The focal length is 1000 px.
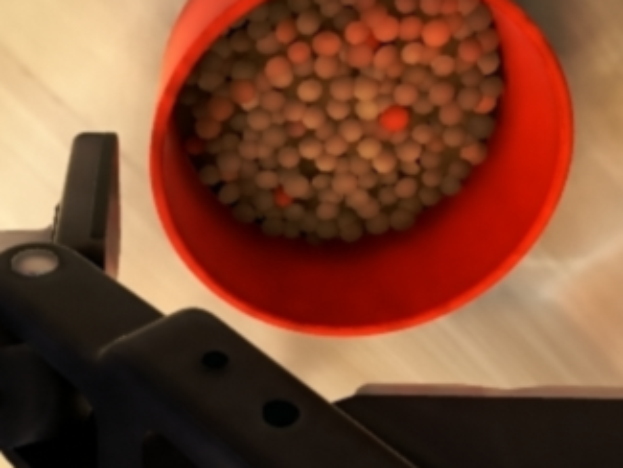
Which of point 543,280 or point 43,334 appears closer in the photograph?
point 43,334

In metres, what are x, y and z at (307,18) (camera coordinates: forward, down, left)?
(0.189, -0.041, 0.001)

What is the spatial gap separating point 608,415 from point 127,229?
0.440 feet

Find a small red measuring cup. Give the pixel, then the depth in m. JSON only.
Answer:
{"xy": [299, 204], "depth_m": 0.211}

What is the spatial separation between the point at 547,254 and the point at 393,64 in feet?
0.21

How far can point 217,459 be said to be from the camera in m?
0.09

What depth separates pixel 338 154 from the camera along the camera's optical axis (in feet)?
0.67

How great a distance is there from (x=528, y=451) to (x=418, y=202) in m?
0.12

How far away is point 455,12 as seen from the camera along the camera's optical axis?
0.19m

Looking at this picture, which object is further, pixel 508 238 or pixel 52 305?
pixel 508 238

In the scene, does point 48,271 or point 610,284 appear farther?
point 610,284

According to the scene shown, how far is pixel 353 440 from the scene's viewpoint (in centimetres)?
8.7

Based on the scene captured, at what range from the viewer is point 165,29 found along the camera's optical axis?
0.636 ft

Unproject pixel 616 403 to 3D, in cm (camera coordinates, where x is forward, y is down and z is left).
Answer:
(10.4, 1.7, -3.0)

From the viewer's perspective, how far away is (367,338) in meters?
0.24

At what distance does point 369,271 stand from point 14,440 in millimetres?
105

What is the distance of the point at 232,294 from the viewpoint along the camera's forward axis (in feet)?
0.61

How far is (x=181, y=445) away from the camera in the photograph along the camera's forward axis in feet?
0.29
